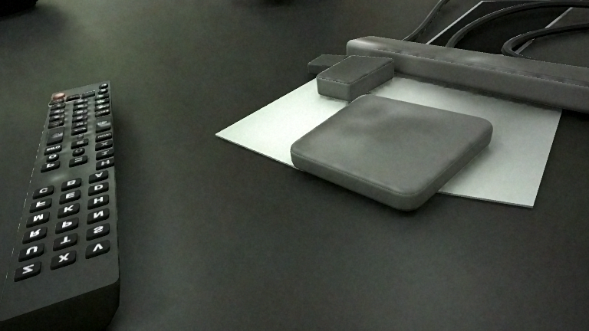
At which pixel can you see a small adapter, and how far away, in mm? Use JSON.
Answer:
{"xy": [341, 78], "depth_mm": 263}

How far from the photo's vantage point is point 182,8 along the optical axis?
53.1cm

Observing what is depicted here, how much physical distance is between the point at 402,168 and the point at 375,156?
15 mm

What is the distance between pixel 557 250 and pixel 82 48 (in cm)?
45.4

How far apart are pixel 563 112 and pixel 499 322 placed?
0.147 m

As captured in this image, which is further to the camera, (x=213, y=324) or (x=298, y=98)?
(x=298, y=98)

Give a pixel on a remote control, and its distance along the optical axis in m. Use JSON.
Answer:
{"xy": [56, 282], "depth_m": 0.149}

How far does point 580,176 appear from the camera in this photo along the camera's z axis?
0.189 metres

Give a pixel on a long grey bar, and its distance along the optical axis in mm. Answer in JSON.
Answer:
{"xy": [517, 79], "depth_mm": 235}

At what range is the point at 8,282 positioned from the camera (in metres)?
0.151

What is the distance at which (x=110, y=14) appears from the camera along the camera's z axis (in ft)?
1.818

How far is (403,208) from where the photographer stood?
0.582 feet

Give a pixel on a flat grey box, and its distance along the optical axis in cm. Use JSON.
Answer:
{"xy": [399, 156], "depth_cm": 19.3}

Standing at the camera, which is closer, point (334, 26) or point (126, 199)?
point (126, 199)

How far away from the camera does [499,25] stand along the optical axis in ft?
1.136

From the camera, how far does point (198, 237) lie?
0.618 ft

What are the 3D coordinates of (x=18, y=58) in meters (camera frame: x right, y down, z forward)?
(-0.287, -0.111, 0.445)

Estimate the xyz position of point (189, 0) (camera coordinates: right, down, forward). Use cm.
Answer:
(-13.7, -21.6, 56.0)

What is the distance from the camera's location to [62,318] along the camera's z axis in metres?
0.143

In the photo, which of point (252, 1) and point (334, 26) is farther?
point (252, 1)

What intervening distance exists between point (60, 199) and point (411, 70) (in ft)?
0.706
